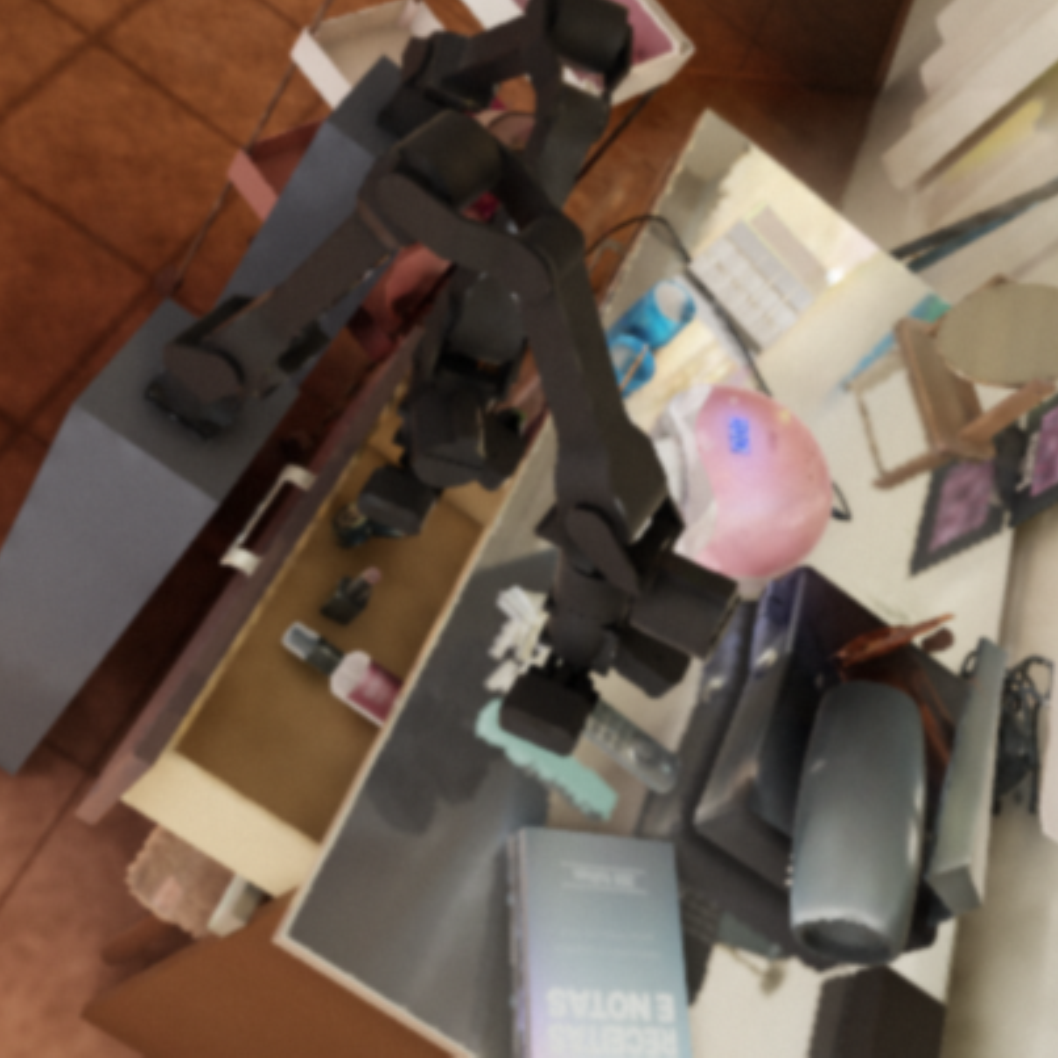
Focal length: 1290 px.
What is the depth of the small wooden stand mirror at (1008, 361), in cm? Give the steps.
True size ≈ 16.1 cm
Edge pixels: (974, 288), (1031, 409)
Size in the image = sqrt((1031 - 974)^2 + (409 - 288)^2) = 134 px
Distance = focal length * true size / size in the image = 1290 * 16.1 / 134 = 155.0 cm
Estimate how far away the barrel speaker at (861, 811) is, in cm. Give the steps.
True size ≈ 22.3 cm
Edge pixels: (841, 963), (879, 683)
Size in the image = sqrt((879 - 841)^2 + (963 - 683)^2) = 283 px
Distance = focal length * true size / size in the image = 1290 * 22.3 / 283 = 101.7 cm
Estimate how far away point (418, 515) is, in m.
1.12
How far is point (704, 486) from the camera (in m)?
1.32
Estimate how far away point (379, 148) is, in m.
1.33
